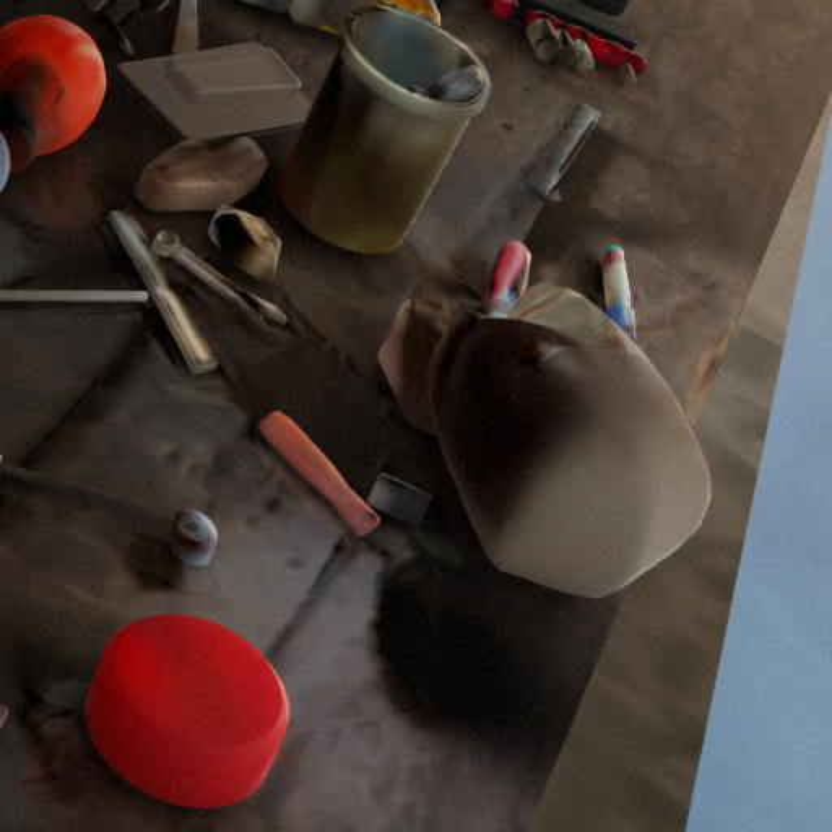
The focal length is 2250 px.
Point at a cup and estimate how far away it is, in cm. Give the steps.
Location: (377, 153)
Opposite edges: (325, 240), (434, 22)
Size in pixels = √((434 - 325)² + (240 - 22)²) = 244 px
Physical size ≈ 16.6 cm
Depth = focal length · physical size / size in pixels = 2250 · 16.6 / 244 = 153.1 cm
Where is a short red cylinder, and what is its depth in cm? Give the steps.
Location: (194, 717)
Opposite edges: (95, 674), (277, 747)
Size in pixels = √((277 - 95)² + (747 - 674)²) = 196 px
Physical size ≈ 9.7 cm
Depth = focal length · physical size / size in pixels = 2250 · 9.7 / 196 = 111.4 cm
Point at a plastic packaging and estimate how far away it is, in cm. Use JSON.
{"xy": [265, 91], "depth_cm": 161.0}
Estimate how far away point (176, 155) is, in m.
1.473
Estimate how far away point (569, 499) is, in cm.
127.9
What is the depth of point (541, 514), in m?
1.278
